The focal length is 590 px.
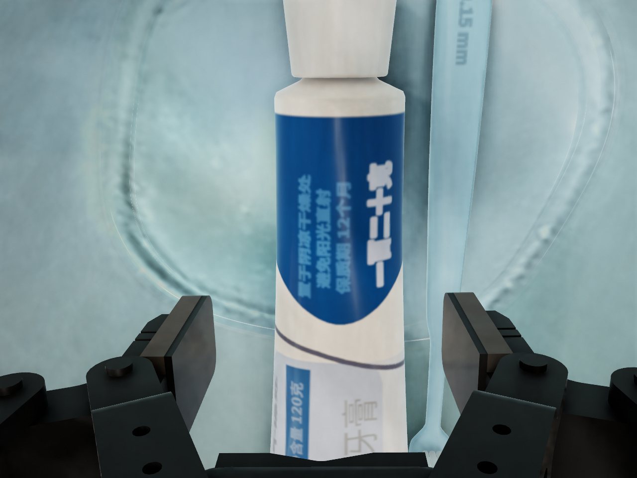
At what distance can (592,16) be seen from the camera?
175 mm

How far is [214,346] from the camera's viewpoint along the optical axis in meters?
0.16

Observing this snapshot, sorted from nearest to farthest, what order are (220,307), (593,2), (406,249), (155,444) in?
(155,444) → (593,2) → (406,249) → (220,307)

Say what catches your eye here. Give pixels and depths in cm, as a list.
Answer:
- light blue toothbrush [453,26]: 16.4 cm

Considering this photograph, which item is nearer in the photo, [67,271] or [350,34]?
[350,34]

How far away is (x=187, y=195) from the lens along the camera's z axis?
0.21 metres

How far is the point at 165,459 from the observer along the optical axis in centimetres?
7.7

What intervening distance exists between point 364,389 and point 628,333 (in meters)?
0.10

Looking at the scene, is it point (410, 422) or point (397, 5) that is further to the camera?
point (410, 422)

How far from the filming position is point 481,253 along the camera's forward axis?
0.23 metres

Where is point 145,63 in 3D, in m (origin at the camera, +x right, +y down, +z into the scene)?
(-0.054, -0.055, 0.184)

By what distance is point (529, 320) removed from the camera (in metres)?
0.23

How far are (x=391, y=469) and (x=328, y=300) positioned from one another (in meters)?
0.09

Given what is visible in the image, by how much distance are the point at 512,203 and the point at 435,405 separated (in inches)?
3.03

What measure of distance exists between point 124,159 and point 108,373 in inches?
4.46

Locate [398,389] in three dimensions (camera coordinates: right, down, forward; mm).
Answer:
(25, 47, 184)

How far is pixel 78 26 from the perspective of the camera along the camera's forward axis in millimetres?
162

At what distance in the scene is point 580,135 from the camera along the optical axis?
19.9cm
